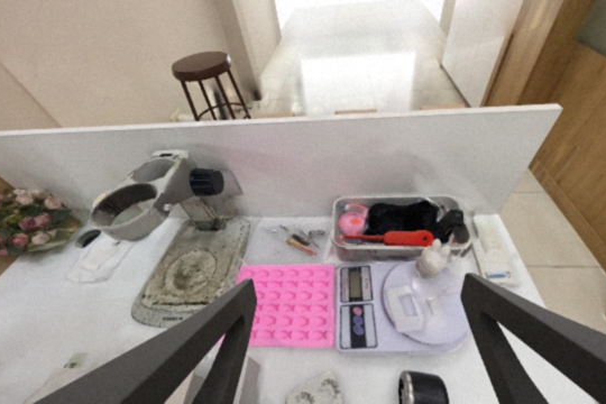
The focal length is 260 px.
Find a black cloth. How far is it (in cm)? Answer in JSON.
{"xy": [402, 214], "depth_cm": 50.7}
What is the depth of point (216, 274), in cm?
49.4
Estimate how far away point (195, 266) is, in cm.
51.3
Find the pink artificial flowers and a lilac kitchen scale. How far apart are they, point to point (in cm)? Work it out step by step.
Pink artificial flowers: pixel (21, 212), depth ≈ 54.0 cm
Lilac kitchen scale: pixel (357, 286), depth ≈ 46.1 cm
Gap in the image plane ≈ 70.5 cm
Depth gap = 54.0 − 46.1 = 7.9 cm
Distance = √(gap in the image plane² + depth gap²) = √(70.5² + 7.9²) = 70.9 cm
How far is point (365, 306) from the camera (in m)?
0.43
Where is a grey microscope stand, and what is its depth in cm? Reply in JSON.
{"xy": [168, 286], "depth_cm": 48.7}
